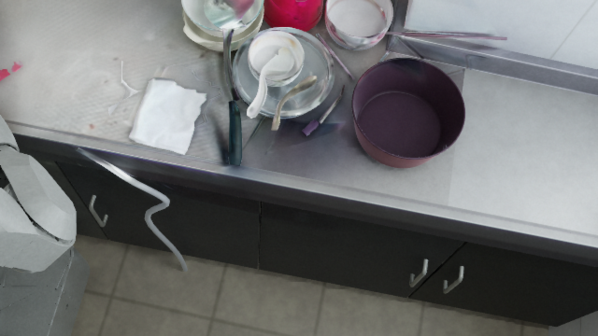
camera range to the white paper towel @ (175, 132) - 4.1 ft
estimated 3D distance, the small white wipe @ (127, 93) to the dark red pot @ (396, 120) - 1.7 ft
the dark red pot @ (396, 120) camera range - 4.2 ft
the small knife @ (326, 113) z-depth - 4.2 ft
